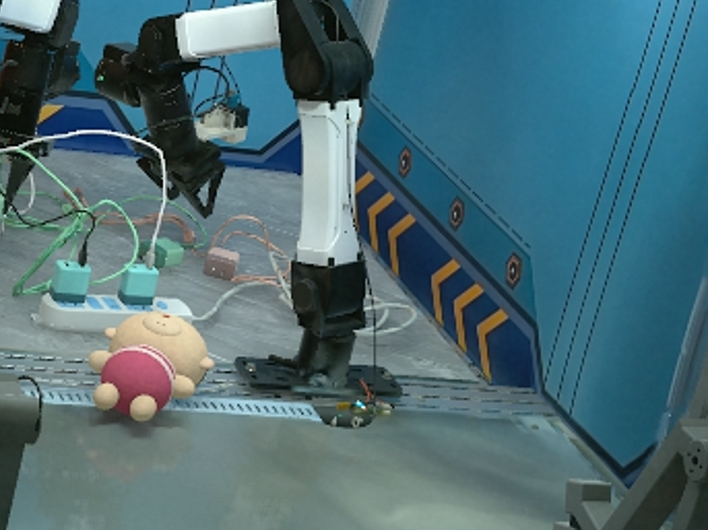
Input: What's the z-distance of the teal plug @ [145, 283] from the camera in centimetres? Digits only.
Output: 289
Input: Estimate the distance between the camera and the plush cartoon doll @ [174, 355]. Give it in centimetres. Digits only.
Output: 270
Input: What's the depth to point [531, 506] in centimetres? Digits only.
Output: 272
